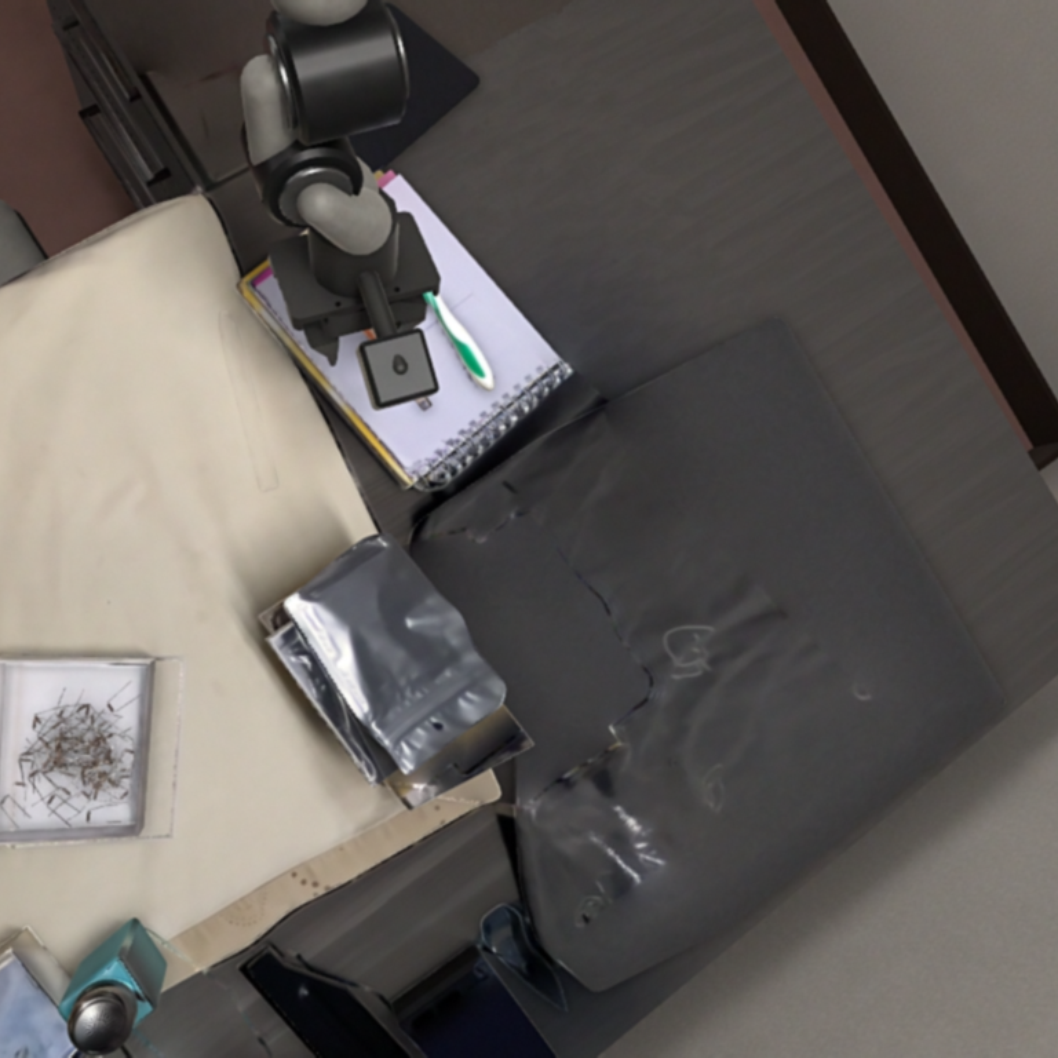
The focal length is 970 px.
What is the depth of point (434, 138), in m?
0.84
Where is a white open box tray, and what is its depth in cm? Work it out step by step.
Pixel: (104, 677)
Endpoints: (63, 840), (73, 657)
Span in pixels = √((73 − 63)² + (840 − 657)²) = 183 px
Actual span ≈ 13.2 cm
Distance from the camera = focal length × actual span ÷ span in pixels = 970 × 13.2 ÷ 183 = 70.0 cm
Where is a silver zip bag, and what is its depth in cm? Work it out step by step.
Pixel: (418, 663)
Endpoints: (330, 563), (459, 736)
Span in pixels = √((459 − 330)² + (736 − 563)²) = 216 px
Actual span ≈ 14.8 cm
Distance from the camera = focal length × actual span ÷ span in pixels = 970 × 14.8 ÷ 216 = 66.5 cm
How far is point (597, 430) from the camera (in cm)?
82.6
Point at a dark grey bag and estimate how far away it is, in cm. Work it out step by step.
Pixel: (672, 557)
Endpoints: (546, 435), (800, 869)
Span in pixels = √((800 − 546)² + (869 − 435)²) = 503 px
Actual span ≈ 42.8 cm
Distance from the camera = focal length × actual span ÷ span in pixels = 970 × 42.8 ÷ 503 = 82.5 cm
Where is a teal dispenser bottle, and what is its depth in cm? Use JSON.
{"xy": [120, 956], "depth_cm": 64.8}
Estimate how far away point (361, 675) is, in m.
0.65
